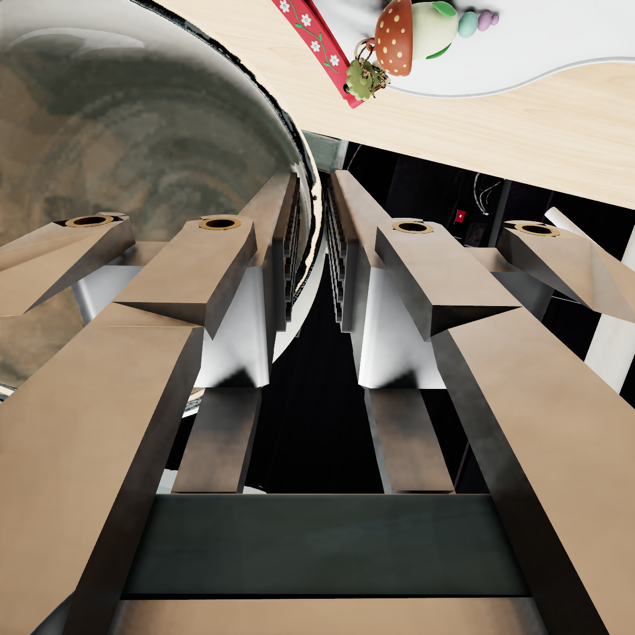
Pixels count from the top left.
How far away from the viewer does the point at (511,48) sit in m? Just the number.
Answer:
0.219
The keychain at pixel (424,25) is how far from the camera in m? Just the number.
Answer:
0.192
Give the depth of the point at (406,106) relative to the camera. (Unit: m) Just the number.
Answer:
0.349
